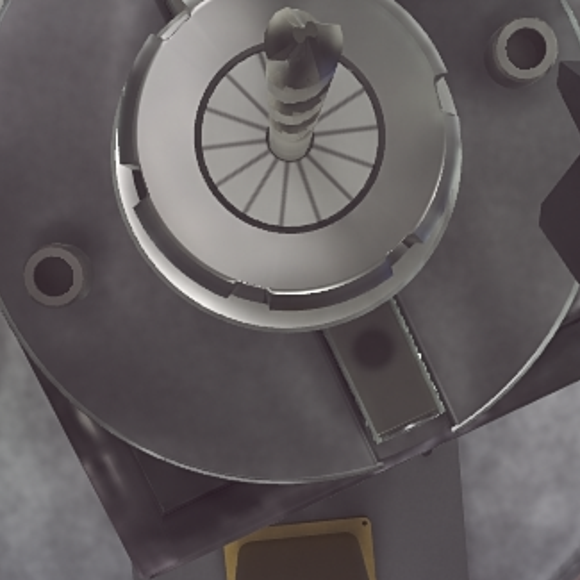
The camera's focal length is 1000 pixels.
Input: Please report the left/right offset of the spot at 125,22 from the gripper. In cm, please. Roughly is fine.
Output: left 3 cm
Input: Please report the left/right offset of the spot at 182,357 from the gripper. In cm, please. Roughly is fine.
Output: left 2 cm
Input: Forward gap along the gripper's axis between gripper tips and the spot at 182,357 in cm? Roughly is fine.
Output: 6 cm
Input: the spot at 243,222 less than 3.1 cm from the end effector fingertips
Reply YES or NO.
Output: YES
